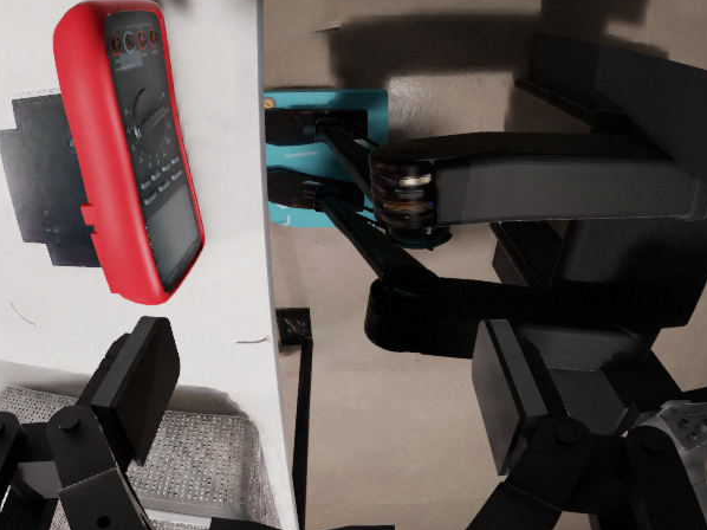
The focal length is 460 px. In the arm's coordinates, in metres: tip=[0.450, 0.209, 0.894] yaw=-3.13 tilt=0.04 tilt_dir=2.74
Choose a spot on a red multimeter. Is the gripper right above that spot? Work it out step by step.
Red multimeter: pixel (109, 131)
Going straight down, the gripper lands at: (335, 48)
Error right in the picture ≈ -0.122 m
Error up in the picture ≈ 0.029 m (measured parallel to the ground, though from here the point appears below the landing spot)
Picture right, in the arm's axes = (cos(yaw), sin(yaw)) = (cos(-3.13), sin(-3.13)) = (-1.000, -0.012)
Picture up, in the arm's axes = (-sin(yaw), cos(yaw)) = (0.012, -1.000)
Move = error right × picture right + error up × picture up = -0.122 × (-1.000, -0.012) + 0.029 × (0.012, -1.000) = (0.122, -0.028) m
New position = tip + move = (0.450, 0.209) + (0.122, -0.028) = (0.572, 0.181) m
Length of the move = √(0.122² + (-0.028)²) = 0.125 m
Lined up (within 0.02 m)? 0.125 ≥ 0.02, so no
